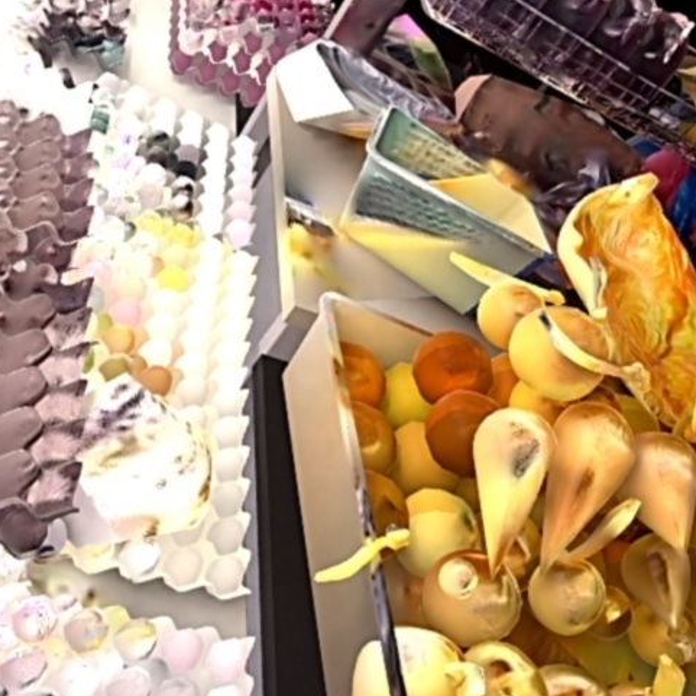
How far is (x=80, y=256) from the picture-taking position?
1201 mm

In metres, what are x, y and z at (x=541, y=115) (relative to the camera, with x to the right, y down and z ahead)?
(0.391, -0.469, 1.767)

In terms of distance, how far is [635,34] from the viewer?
4.844ft

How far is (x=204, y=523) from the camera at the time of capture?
1.036 m

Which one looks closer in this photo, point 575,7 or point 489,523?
point 489,523

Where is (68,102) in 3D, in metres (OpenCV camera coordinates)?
(-0.367, -0.325, 1.177)

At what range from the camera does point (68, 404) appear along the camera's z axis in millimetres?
884

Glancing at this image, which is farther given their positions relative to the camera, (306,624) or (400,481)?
(400,481)

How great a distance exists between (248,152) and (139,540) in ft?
2.807

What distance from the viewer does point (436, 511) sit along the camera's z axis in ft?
3.596

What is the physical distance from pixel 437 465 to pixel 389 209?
41.4cm

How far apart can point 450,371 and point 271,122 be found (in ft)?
2.110

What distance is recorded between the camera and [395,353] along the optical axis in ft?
4.175

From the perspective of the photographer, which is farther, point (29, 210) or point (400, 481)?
point (400, 481)

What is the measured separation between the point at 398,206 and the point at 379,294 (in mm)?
137

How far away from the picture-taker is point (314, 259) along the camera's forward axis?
1.311 meters

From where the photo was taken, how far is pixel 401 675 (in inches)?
33.46
